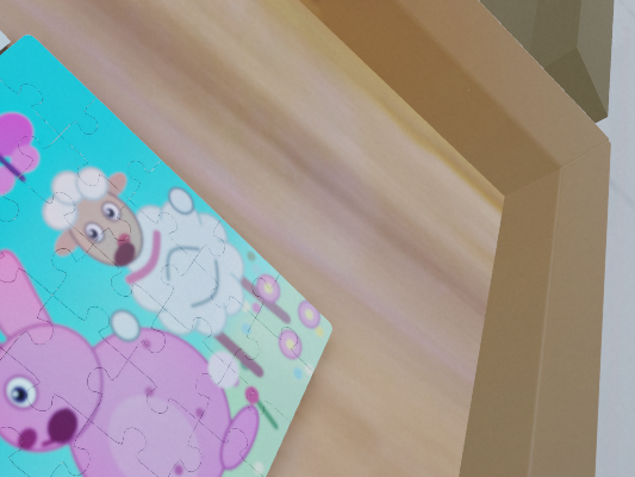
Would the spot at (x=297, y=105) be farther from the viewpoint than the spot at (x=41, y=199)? yes
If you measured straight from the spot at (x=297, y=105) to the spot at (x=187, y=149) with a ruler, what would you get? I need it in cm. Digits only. 4
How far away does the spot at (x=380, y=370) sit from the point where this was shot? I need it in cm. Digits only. 21
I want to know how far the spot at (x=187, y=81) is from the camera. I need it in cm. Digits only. 21
